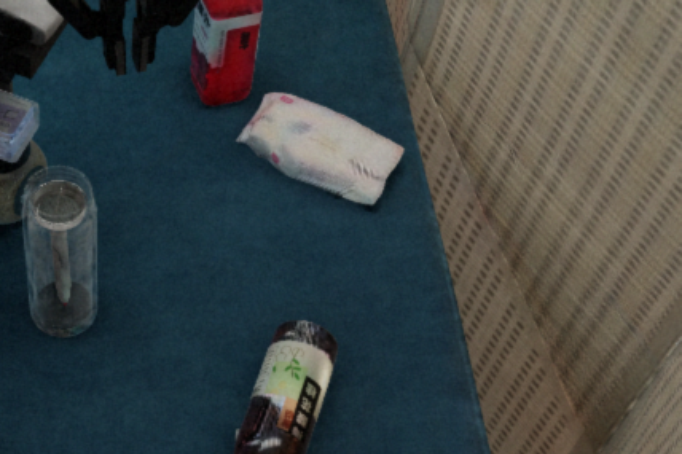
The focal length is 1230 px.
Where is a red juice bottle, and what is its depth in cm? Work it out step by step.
Position in the image: (215, 69)
Opposite edges: (191, 49), (256, 54)
Span in the image = √((256 - 191)² + (54 - 49)²) = 65 px
True span ≈ 7.6 cm
Depth = focal length × true span / span in the image = 1230 × 7.6 / 65 = 143.8 cm
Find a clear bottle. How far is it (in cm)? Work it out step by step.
Position in the image: (58, 262)
Opposite edges: (25, 251), (97, 251)
Span in the image = 97 - 25 = 72 px
True span ≈ 6.5 cm
Depth = focal length × true span / span in the image = 1230 × 6.5 / 72 = 111.0 cm
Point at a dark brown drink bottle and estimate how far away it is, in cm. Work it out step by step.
Position in the image: (298, 360)
Opposite edges: (250, 397), (317, 418)
Span in the image = √((317 - 250)² + (418 - 397)²) = 70 px
True span ≈ 6.4 cm
Depth = focal length × true span / span in the image = 1230 × 6.4 / 70 = 112.5 cm
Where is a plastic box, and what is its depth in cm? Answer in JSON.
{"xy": [11, 112], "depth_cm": 116.7}
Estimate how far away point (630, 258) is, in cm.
133.4
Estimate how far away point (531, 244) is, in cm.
147.5
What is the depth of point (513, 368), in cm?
162.3
